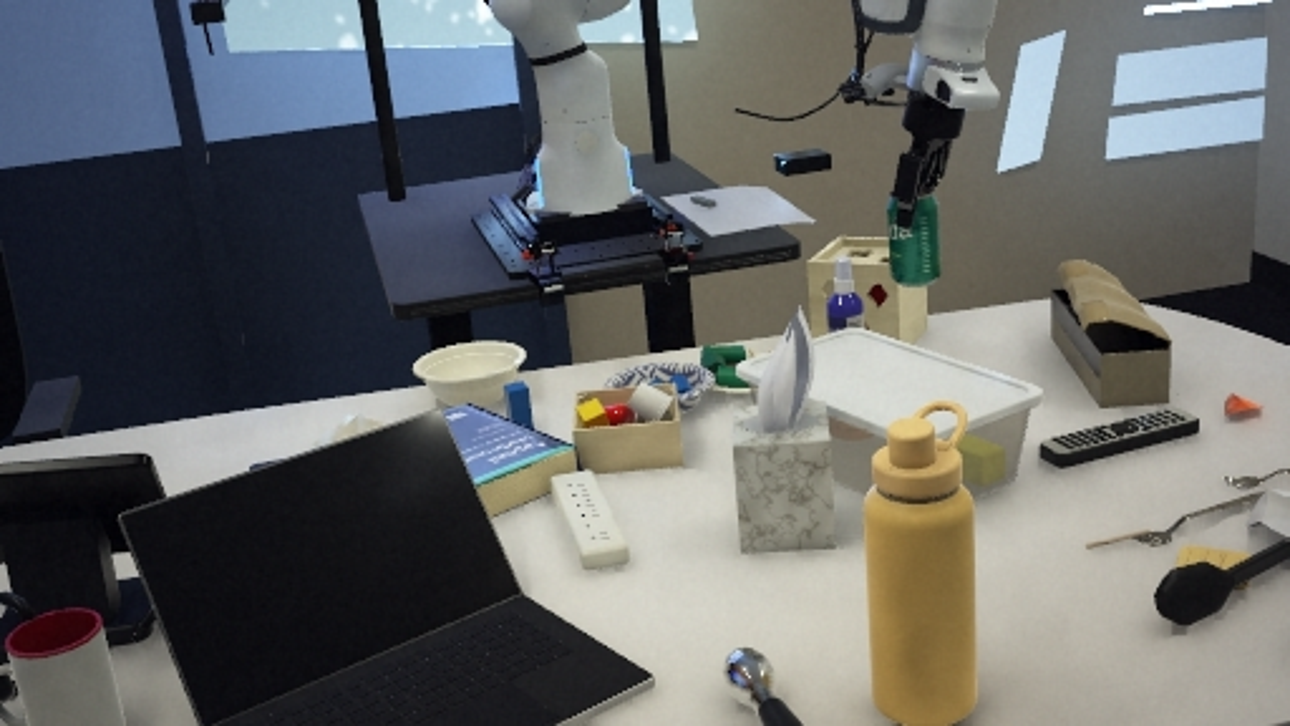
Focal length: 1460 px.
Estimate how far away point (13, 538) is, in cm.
144.1
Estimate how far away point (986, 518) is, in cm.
156.9
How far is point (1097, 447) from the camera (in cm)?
167.1
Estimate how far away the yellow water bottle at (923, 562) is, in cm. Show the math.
True size: about 8.6 cm
Endpoints: (866, 564), (974, 562)
Apparent size = sqrt((974 - 866)^2 + (564 - 562)^2) = 108 px
Depth = focal length * true size / apparent size = 1460 * 8.6 / 108 = 116.3 cm
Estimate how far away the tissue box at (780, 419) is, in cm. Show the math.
True size: about 21.5 cm
Endpoints: (776, 347), (788, 551)
Apparent size = sqrt((788 - 776)^2 + (551 - 347)^2) = 204 px
Depth = focal length * true size / apparent size = 1460 * 21.5 / 204 = 153.9 cm
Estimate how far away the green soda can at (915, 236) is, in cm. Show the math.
True size: about 6.3 cm
Endpoints: (889, 238), (939, 236)
Apparent size = sqrt((939 - 889)^2 + (238 - 236)^2) = 50 px
Depth = focal length * true size / apparent size = 1460 * 6.3 / 50 = 184.0 cm
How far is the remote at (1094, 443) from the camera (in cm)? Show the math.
True size: about 19.7 cm
Endpoints: (1040, 457), (1196, 418)
Apparent size = sqrt((1196 - 1040)^2 + (457 - 418)^2) = 161 px
Depth = focal length * true size / apparent size = 1460 * 19.7 / 161 = 178.6 cm
